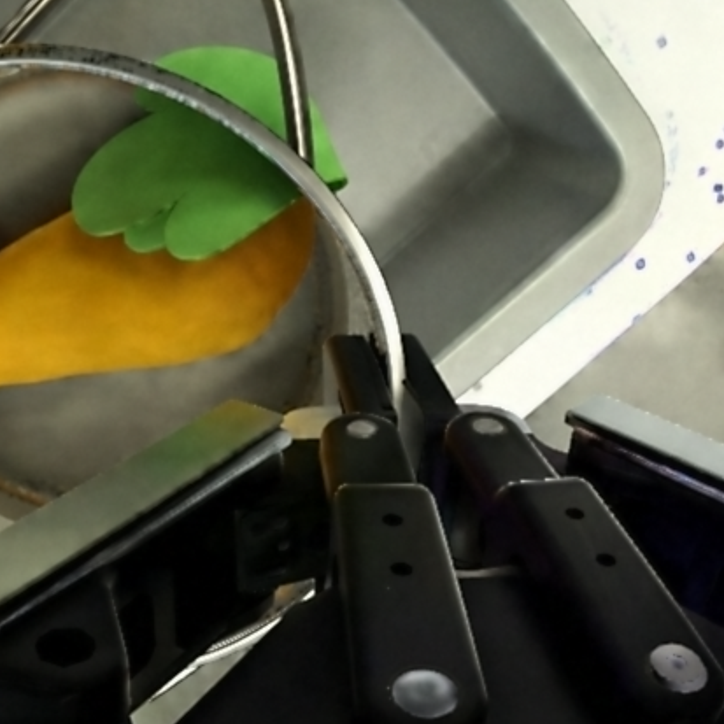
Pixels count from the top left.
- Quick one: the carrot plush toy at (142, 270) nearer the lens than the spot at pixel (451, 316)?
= Yes.
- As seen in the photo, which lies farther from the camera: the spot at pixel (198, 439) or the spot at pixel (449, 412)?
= spot at pixel (449, 412)
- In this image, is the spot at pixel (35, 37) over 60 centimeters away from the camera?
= No.
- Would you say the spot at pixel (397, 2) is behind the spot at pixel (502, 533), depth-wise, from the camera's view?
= Yes.
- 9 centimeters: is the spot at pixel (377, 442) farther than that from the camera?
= Yes.
